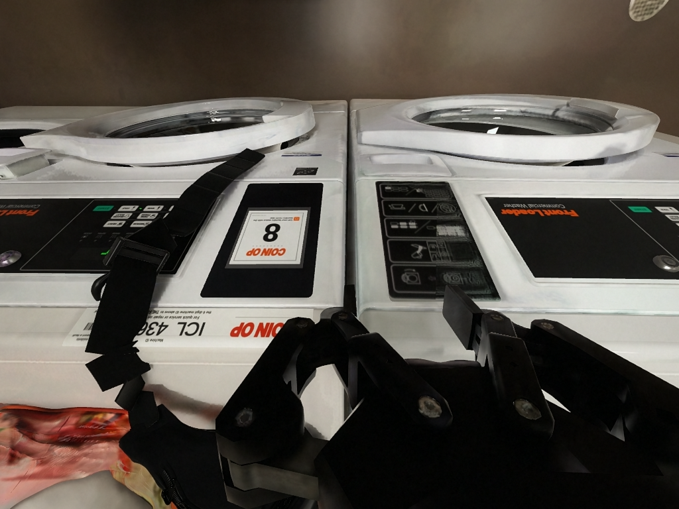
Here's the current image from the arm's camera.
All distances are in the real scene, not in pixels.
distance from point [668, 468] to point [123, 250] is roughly 12.4 inches
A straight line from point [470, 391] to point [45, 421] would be 18.5 inches long.
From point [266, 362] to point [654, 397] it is 4.7 inches.
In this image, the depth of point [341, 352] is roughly 4.7 inches.
